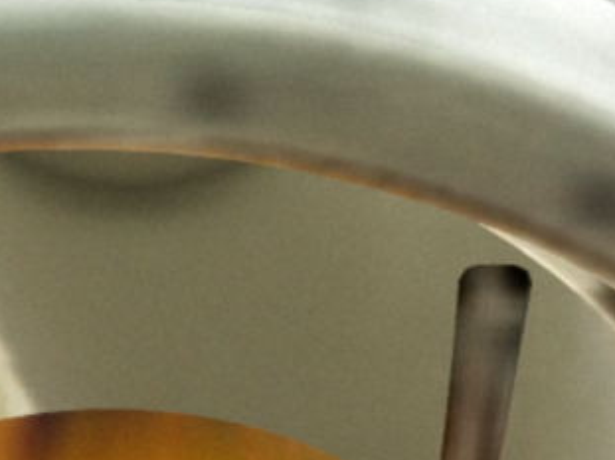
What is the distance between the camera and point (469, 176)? Depth: 8.6 centimetres.
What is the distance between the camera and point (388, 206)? Depth: 24.2 centimetres.
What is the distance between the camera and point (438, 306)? Depth: 21.5 centimetres.
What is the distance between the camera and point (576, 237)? Depth: 8.8 centimetres.
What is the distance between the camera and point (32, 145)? Depth: 8.5 centimetres.
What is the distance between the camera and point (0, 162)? Depth: 27.6 centimetres.
